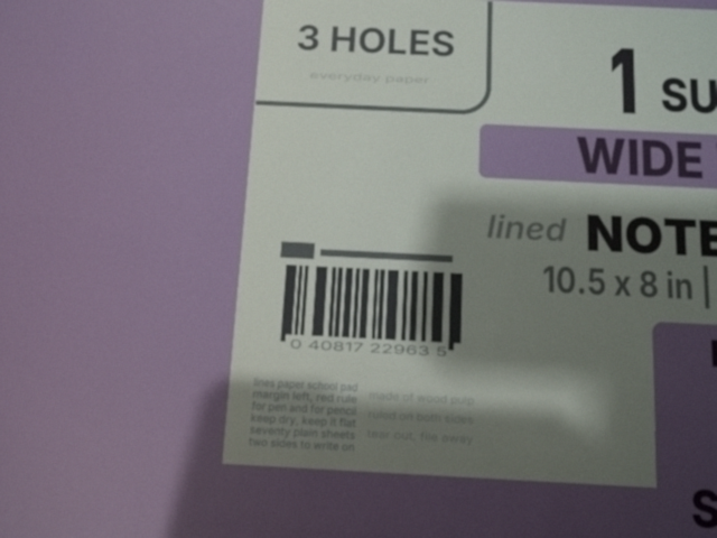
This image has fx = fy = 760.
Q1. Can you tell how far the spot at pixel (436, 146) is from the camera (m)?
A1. 0.148 m

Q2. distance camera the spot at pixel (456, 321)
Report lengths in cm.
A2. 14.0 cm

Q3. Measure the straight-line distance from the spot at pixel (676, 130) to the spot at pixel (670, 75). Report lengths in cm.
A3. 1.2 cm

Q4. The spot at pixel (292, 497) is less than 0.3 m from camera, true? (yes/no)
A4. yes

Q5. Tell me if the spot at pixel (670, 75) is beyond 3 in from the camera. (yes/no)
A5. yes

